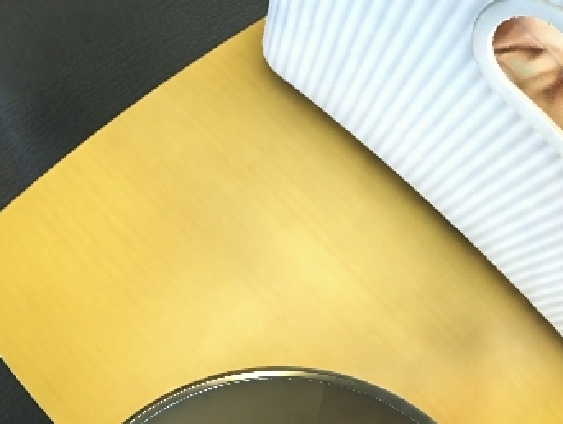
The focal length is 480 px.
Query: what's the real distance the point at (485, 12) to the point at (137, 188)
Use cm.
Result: 15.4
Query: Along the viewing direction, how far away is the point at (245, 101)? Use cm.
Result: 23.0
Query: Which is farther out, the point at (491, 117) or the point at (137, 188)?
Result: point at (137, 188)
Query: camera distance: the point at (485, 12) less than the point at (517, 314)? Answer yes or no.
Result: yes
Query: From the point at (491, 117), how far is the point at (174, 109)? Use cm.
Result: 14.1
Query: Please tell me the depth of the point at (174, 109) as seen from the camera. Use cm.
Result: 22.2
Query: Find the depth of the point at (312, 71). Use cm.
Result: 20.6
